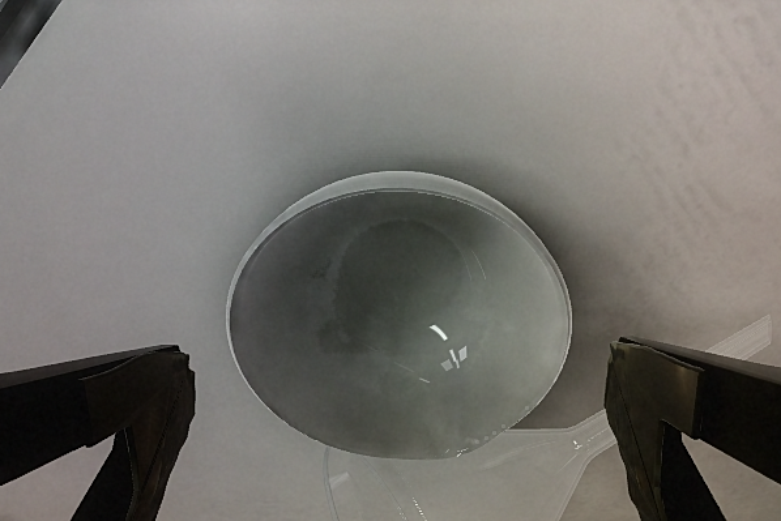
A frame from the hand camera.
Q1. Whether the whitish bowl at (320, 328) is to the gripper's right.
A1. no

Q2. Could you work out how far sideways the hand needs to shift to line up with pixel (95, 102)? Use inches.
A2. Estimate: 2.3 in to the left.

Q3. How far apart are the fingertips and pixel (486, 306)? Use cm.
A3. Estimated at 3.6 cm.

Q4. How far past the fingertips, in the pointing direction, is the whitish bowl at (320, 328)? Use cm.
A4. Around 3.1 cm to go.

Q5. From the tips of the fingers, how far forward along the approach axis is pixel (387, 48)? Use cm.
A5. 2.6 cm.

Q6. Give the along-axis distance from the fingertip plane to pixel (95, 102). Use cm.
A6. 2.8 cm.

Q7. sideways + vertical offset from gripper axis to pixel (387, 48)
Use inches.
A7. You'd move 0.1 in to the left and 2.2 in up.

